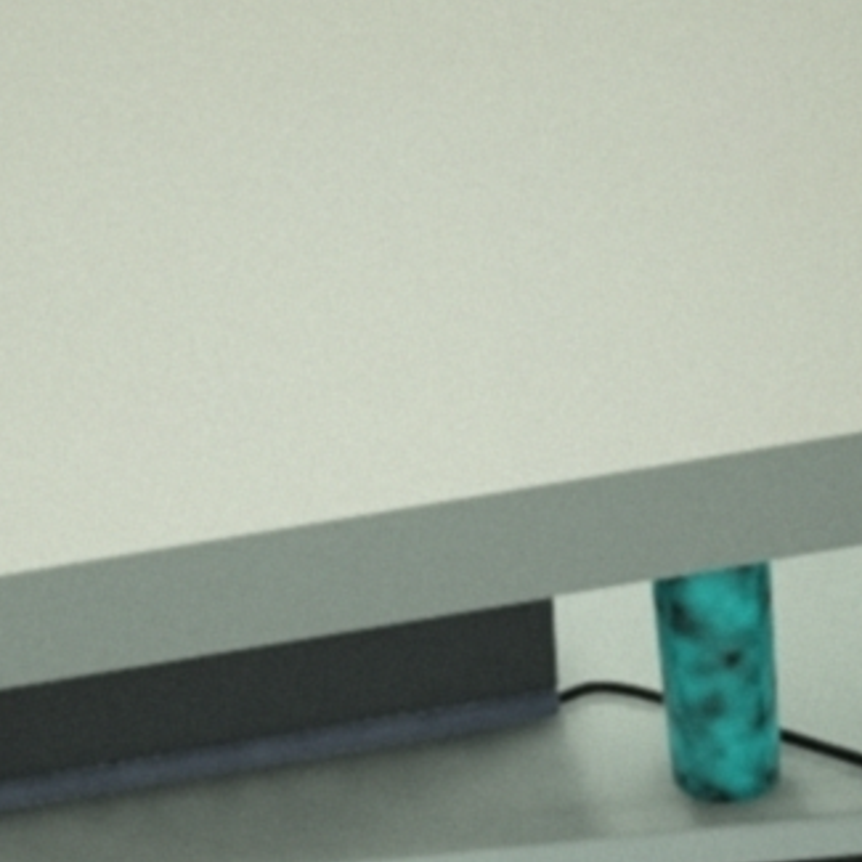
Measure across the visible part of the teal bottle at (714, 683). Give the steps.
Actual size ~ 4.4 cm
Endpoints: (663, 687), (777, 680)
Apparent size = sqrt((777 - 663)**2 + (687 - 680)**2) = 114 px
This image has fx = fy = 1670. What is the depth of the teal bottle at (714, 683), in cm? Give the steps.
Depth = focal length * actual size / apparent size = 1670 * 4.4 / 114 = 64.5 cm
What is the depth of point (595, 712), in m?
0.743
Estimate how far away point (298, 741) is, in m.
0.738
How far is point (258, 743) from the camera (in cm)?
73.8
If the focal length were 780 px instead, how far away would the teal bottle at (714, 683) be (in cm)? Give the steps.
Depth = focal length * actual size / apparent size = 780 * 4.4 / 114 = 30.1 cm
